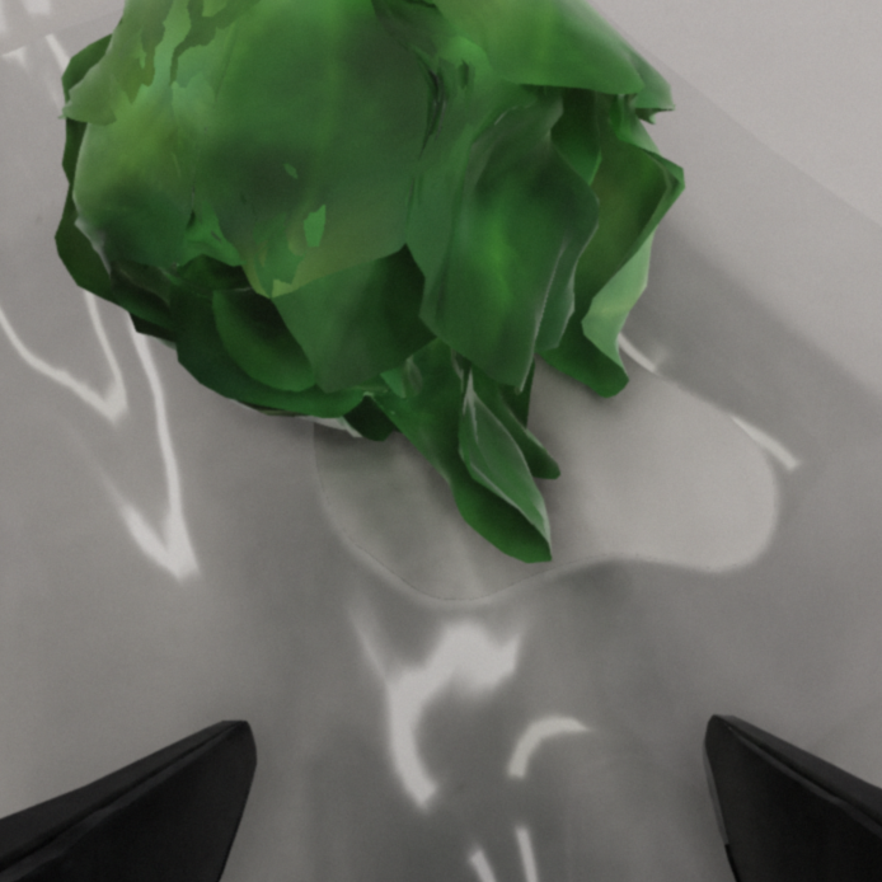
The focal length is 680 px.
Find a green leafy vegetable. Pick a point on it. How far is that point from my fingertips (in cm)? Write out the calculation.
Where the fingertips would meet: at (479, 706), depth ~ 12.1 cm
Green leafy vegetable: at (318, 151), depth ~ 10.9 cm
Ahead = object depth - fingertip depth = 10.9 - 12.1 = -1.2 cm
Right of the fingertips ~ -2.6 cm
Down from the fingertips ~ -9.5 cm
Distance = sqrt(ahead**2 + right**2 + down**2) = sqrt((-1.2)**2 + (-2.6)**2 + (-9.5)**2) = 9.9 cm
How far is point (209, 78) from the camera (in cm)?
11.6
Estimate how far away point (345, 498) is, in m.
0.17
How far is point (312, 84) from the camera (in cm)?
11.2
